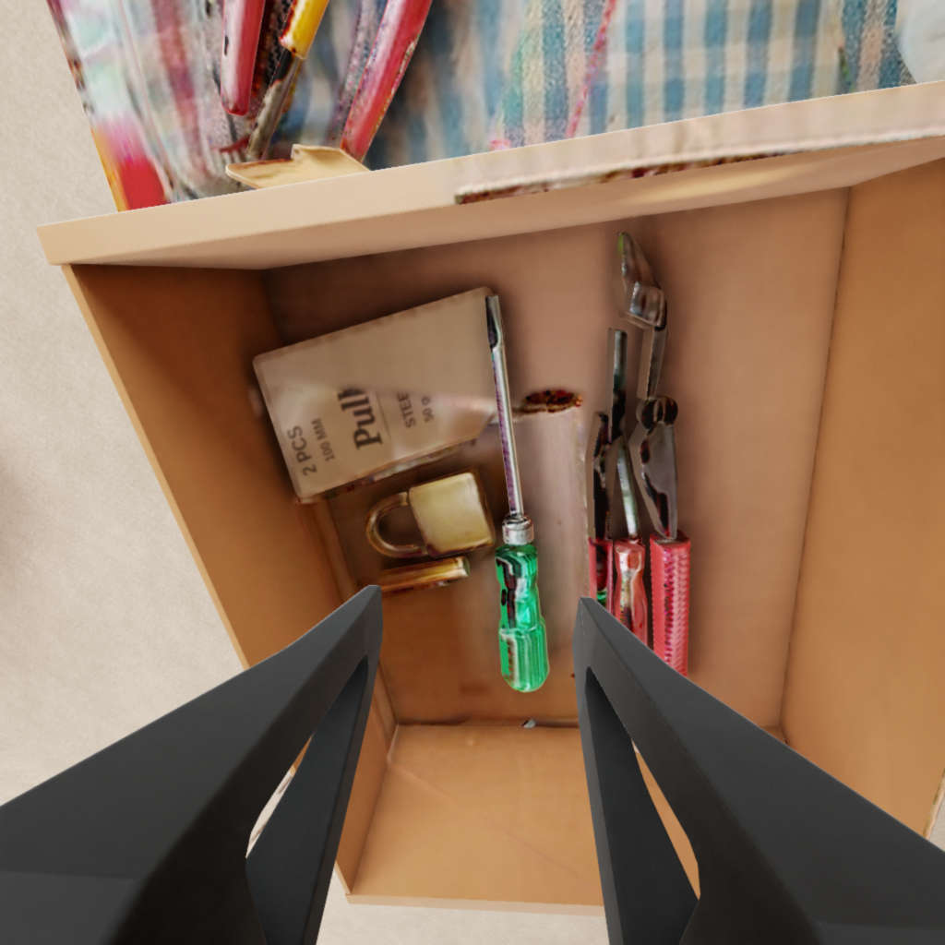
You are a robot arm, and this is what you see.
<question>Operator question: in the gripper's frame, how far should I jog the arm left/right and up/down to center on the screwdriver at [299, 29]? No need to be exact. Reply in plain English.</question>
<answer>The sideways and vertical offset from the gripper's axis to the screwdriver at [299, 29] is 0.06 m to the left and 0.13 m up.</answer>
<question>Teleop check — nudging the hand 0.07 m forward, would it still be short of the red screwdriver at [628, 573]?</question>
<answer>yes</answer>
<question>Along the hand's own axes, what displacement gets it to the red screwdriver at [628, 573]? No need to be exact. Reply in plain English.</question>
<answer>The fingertips will meet the red screwdriver at [628, 573] after a gripper-frame move of 0.06 m to the right, 0.06 m down and 0.09 m forward.</answer>
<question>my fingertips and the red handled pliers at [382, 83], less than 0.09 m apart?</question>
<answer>no</answer>
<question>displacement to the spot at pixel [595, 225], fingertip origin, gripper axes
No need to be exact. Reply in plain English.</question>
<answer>The fingertips need to go 0.04 m to the right, 0.08 m up and 0.11 m forward.</answer>
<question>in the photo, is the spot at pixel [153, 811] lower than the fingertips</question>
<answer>Yes.</answer>
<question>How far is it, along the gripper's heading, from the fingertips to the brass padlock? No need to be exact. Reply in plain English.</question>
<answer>Looks like 0.10 m.</answer>
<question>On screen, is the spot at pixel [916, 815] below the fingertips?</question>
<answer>Yes.</answer>
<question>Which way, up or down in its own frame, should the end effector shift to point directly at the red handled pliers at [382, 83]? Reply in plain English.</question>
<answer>For pointing at the red handled pliers at [382, 83], the required vertical shift in gripper coordinates is up.</answer>
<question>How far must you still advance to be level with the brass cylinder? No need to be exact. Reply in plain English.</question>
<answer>Approx. 0.10 m.</answer>
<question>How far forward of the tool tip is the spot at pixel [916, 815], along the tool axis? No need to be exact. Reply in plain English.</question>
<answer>About 0.02 m.</answer>
